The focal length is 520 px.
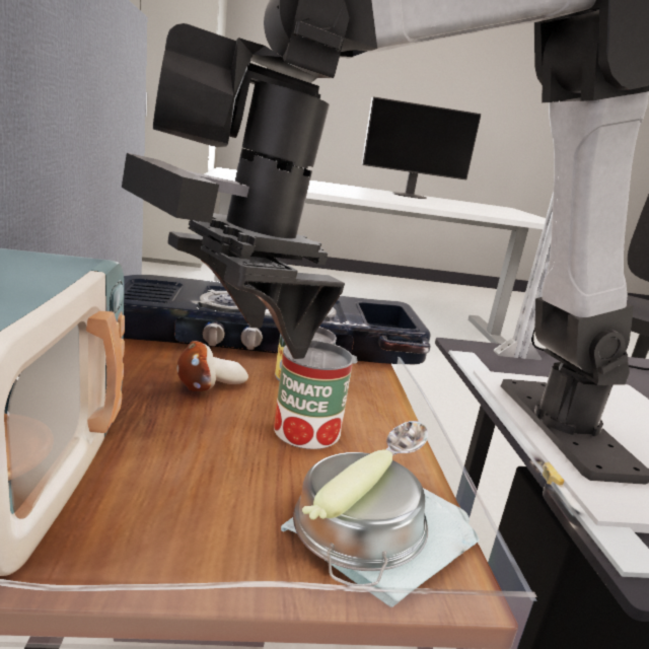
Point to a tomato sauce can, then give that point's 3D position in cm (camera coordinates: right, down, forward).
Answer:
(314, 420), at (-0.9, 8.7, 47.3)

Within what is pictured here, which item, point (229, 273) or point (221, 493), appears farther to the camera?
point (221, 493)

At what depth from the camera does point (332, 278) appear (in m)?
0.424

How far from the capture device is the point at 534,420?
0.592 m

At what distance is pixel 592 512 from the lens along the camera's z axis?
446mm

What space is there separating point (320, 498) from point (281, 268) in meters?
0.162

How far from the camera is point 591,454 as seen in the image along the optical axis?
1.701ft

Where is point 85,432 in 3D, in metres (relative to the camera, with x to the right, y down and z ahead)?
(-0.186, 0.084, 0.405)

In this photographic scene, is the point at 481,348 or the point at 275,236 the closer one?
the point at 275,236

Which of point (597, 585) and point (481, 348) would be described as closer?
point (597, 585)

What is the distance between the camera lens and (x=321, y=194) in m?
2.357

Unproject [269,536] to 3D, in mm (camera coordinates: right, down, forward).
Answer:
(-39, 152, 372)

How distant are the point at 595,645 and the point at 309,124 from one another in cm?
79.1

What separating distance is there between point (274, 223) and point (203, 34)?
13.2cm

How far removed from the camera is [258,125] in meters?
0.375

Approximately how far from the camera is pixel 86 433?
40.6 centimetres

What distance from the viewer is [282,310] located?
1.357ft

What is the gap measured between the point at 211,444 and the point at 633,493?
391 millimetres

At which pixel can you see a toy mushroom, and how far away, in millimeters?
(193, 360), 539 millimeters
